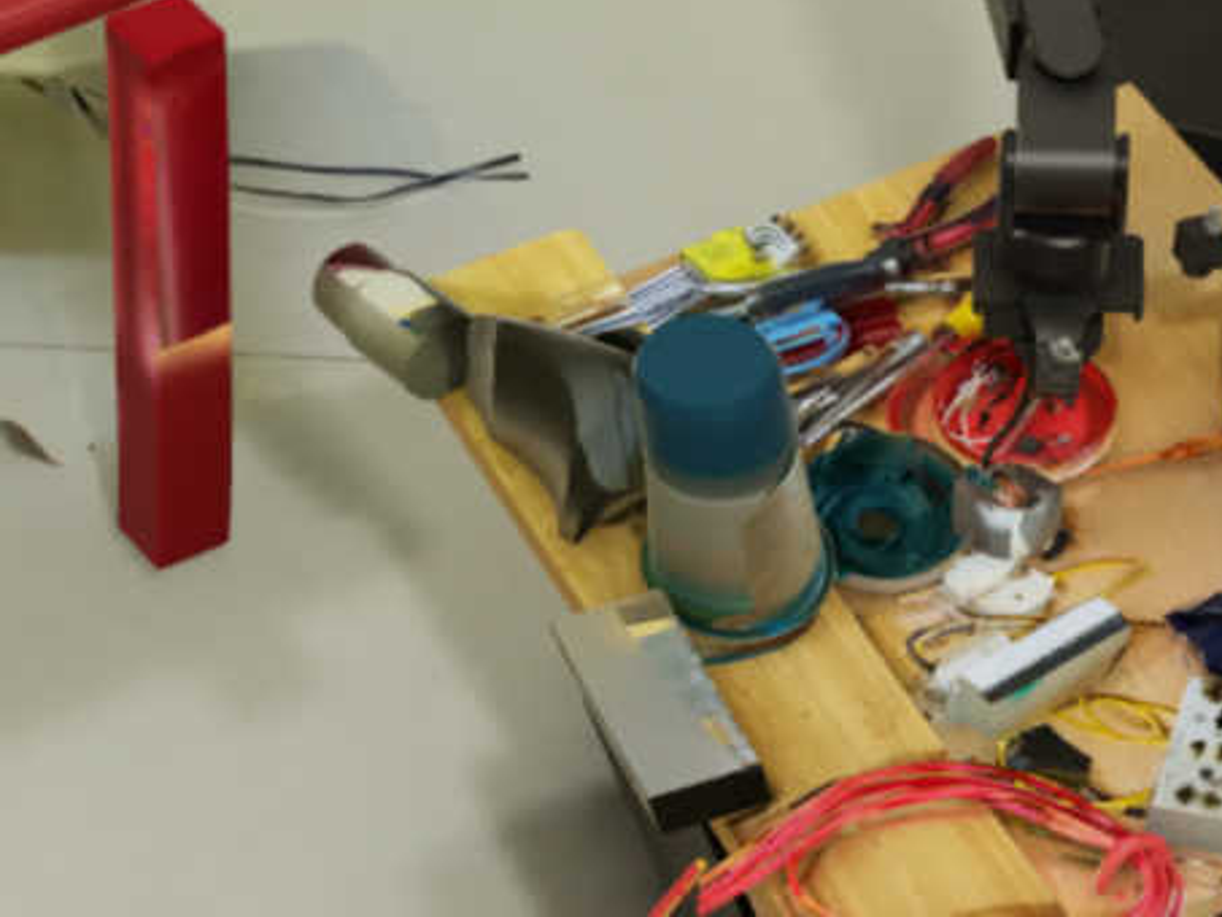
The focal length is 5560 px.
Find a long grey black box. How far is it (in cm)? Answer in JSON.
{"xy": [670, 710], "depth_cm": 312.7}
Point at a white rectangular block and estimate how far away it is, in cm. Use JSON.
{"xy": [1007, 699], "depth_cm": 317.0}
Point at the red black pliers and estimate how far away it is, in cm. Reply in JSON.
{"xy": [905, 241], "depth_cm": 351.6}
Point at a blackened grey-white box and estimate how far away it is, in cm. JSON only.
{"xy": [1199, 753], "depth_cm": 314.3}
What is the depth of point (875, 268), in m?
3.447
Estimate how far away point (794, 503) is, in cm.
319.2
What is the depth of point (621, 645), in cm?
316.6
